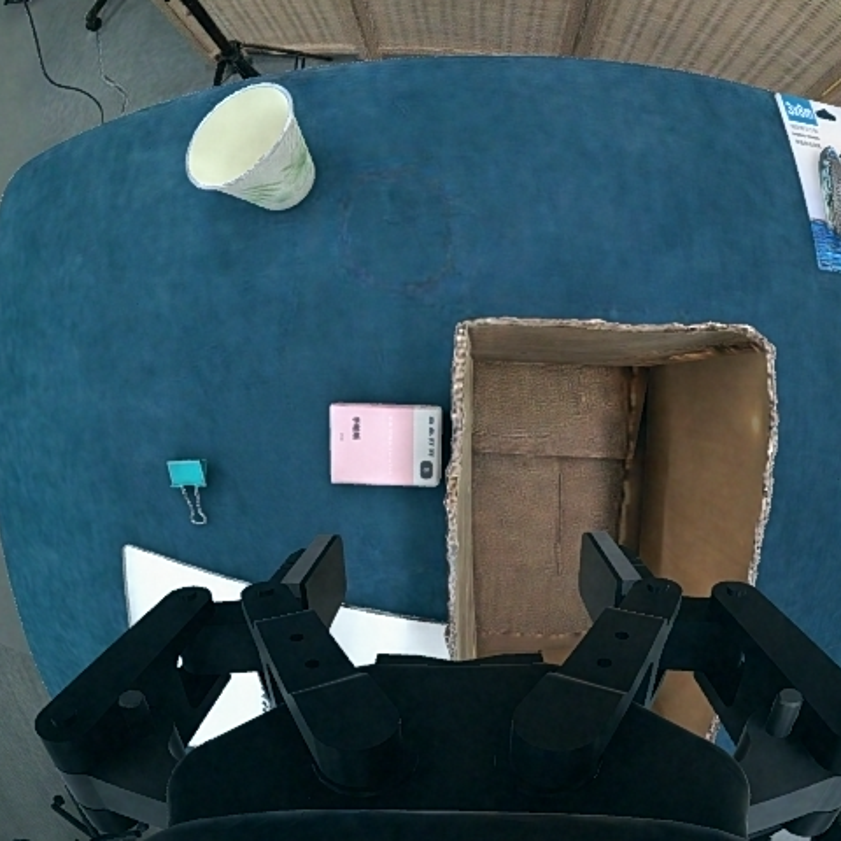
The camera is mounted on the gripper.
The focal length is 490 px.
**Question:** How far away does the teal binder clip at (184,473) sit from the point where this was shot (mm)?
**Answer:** about 339 millimeters

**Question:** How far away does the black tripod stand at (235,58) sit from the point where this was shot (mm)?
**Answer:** about 653 millimeters

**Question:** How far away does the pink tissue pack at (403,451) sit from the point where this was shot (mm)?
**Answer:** about 317 millimeters

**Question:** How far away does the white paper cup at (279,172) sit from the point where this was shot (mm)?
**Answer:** about 275 millimeters

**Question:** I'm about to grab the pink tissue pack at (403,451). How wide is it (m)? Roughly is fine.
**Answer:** about 0.07 meters

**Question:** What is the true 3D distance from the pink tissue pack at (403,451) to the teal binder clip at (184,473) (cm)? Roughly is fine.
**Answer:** about 18 centimeters

